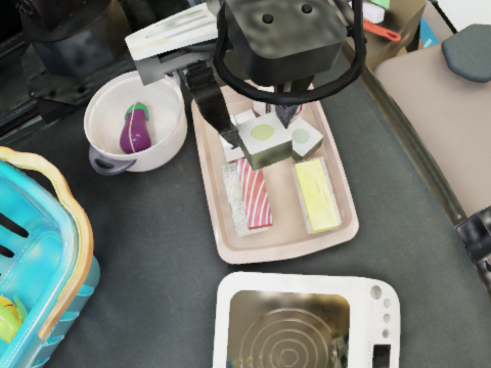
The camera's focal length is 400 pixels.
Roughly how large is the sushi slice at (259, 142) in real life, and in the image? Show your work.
Physical span ≈ 4.2 cm
Opposite edges: (241, 149), (287, 132)
Apparent span = √((287 − 241)² + (149 − 132)²) = 49 px
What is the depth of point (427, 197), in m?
0.402
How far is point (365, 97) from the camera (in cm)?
44.8
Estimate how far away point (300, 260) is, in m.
0.406
